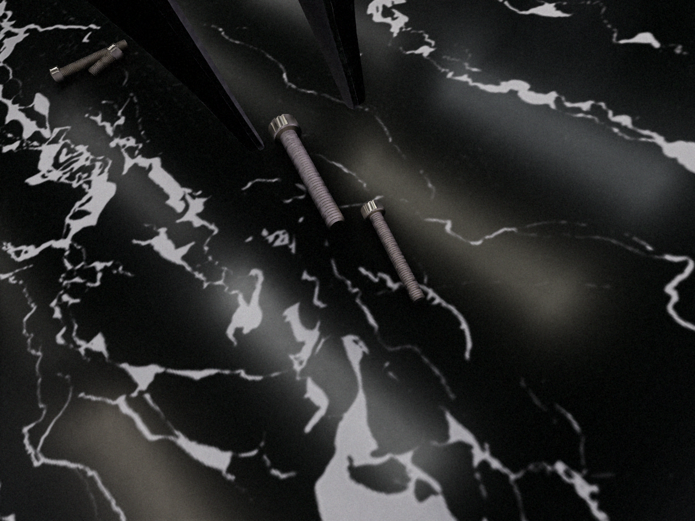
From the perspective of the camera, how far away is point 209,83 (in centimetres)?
10.5

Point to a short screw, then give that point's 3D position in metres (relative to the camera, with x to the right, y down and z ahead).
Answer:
[96,69], at (-0.107, -0.081, 0.211)

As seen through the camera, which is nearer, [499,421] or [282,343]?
[499,421]

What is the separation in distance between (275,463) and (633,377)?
0.091 m

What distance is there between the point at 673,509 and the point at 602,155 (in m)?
0.095

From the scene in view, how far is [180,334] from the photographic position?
5.88 inches

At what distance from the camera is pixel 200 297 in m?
0.154

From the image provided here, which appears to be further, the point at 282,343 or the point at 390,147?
the point at 390,147

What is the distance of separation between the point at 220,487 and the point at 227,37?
0.568ft

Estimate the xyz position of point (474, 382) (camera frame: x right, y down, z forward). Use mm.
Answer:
(32, 31, 126)

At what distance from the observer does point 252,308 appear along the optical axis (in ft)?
0.487

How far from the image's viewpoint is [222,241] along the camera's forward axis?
16.2cm

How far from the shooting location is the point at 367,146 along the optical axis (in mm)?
167

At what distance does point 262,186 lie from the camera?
169 millimetres

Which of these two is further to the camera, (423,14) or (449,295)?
(423,14)

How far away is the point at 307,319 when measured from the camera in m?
0.143

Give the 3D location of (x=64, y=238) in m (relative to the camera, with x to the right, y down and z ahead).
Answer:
(-0.100, -0.008, 0.176)
